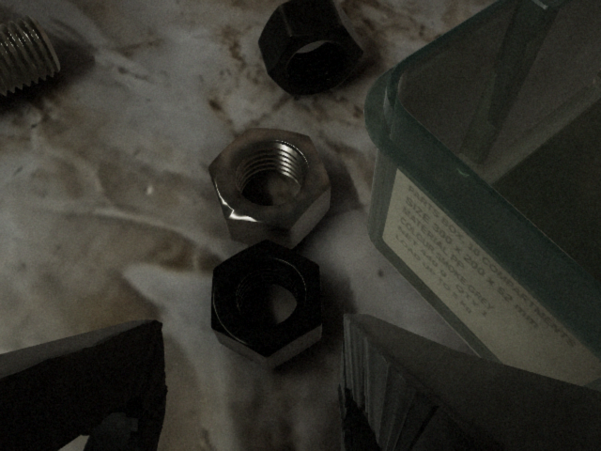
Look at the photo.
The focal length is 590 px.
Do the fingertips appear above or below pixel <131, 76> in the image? below
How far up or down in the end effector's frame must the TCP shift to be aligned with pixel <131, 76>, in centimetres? 3.7 cm up
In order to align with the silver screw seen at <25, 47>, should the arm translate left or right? left
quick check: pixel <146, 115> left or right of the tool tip left
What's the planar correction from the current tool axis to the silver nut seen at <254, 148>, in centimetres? 0.2 cm to the left and 2.4 cm up
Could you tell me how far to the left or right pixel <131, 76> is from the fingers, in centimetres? 3.5 cm to the left
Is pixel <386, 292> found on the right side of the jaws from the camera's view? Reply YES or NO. YES
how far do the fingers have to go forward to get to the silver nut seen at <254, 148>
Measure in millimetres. 44 mm
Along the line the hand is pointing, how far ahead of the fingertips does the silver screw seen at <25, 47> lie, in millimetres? 63 mm
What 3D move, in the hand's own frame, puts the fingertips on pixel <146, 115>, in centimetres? 3.0 cm to the left, 2.8 cm up and 6.6 cm forward
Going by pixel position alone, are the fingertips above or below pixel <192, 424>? above
